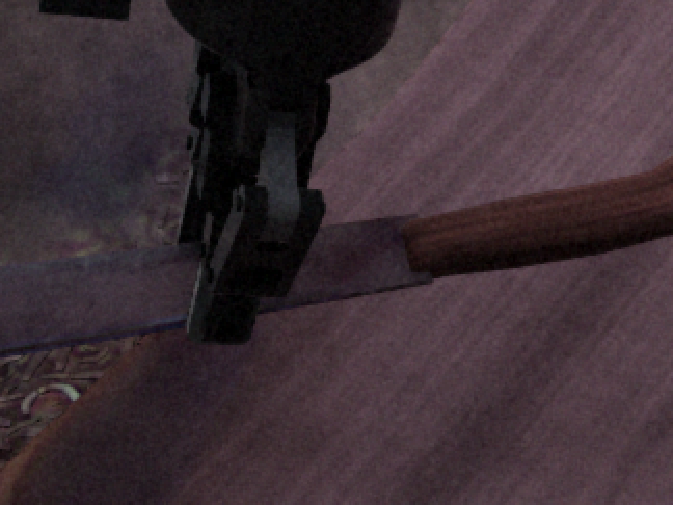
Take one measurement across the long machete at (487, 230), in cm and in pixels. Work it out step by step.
Actual size ≈ 2.4 cm
Edges: (482, 203), (495, 269)
Size in the image = √((495 - 482)² + (269 - 203)²) = 67 px
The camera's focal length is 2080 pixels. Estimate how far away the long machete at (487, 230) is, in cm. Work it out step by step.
Distance = focal length × actual size / size in the image = 2080 × 2.4 / 67 = 74.5 cm
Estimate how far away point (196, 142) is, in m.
0.711
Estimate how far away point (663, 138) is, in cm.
84.2
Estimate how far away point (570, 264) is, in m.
0.798
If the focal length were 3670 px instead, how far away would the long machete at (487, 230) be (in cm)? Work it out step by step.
Distance = focal length × actual size / size in the image = 3670 × 2.4 / 67 = 131.5 cm
